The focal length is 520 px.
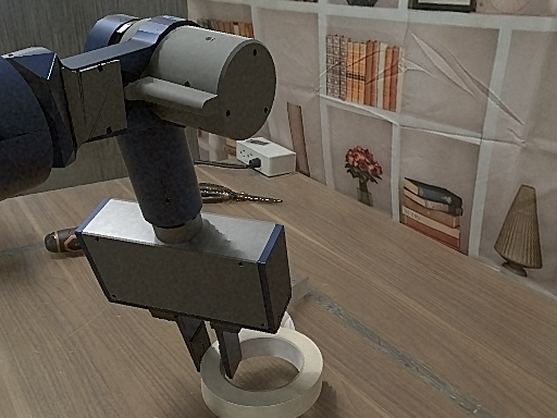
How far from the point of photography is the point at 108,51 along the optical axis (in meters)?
0.27

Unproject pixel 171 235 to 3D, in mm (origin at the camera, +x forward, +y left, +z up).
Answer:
(390, 76, -20)

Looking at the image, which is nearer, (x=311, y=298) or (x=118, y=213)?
(x=118, y=213)

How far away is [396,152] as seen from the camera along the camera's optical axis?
87.4 cm

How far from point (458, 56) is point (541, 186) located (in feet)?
0.72

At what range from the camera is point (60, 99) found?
0.781 feet

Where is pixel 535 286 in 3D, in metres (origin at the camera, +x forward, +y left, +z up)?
(0.713, -0.374, -0.113)

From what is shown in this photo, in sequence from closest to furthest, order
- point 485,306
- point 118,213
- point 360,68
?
point 118,213
point 485,306
point 360,68

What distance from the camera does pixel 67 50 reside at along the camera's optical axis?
2120 millimetres

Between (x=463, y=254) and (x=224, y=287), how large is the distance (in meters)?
0.53

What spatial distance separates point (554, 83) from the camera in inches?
24.70

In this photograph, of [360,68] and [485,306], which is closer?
[485,306]

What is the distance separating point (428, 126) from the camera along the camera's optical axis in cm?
80.1

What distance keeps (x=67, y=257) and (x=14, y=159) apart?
0.64 m

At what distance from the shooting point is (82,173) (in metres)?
2.31

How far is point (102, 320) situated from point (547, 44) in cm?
64.7

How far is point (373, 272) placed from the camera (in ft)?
2.49
